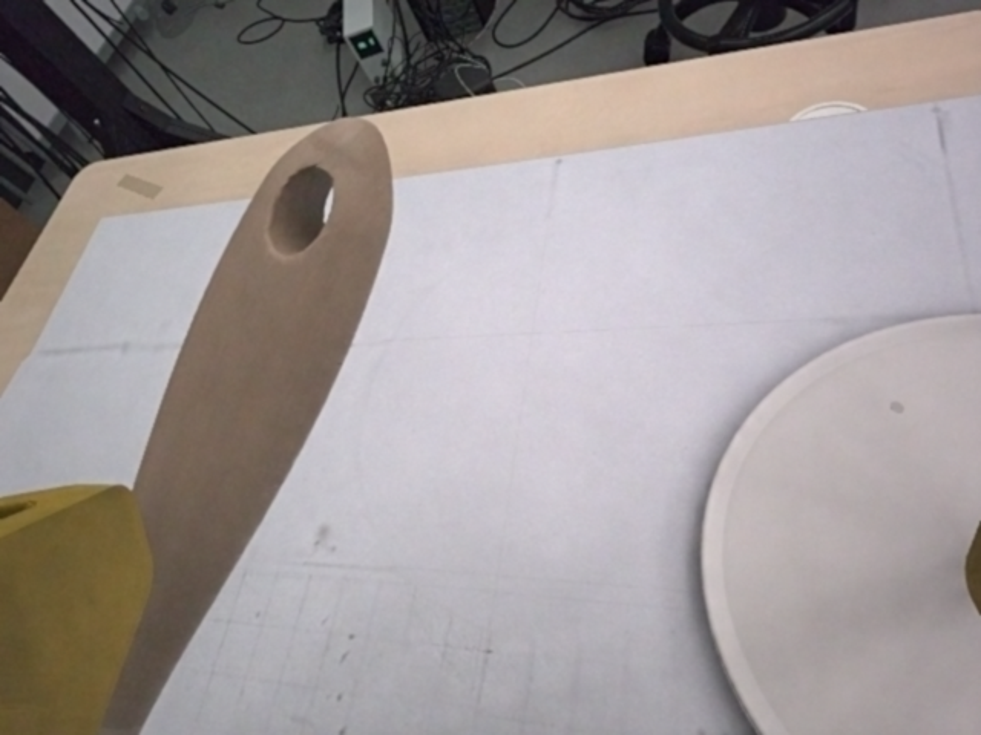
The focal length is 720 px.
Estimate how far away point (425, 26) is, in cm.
167.6
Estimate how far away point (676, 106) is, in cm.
46.1
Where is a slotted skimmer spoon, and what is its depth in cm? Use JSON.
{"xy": [269, 378], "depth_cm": 10.8}
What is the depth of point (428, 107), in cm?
55.0
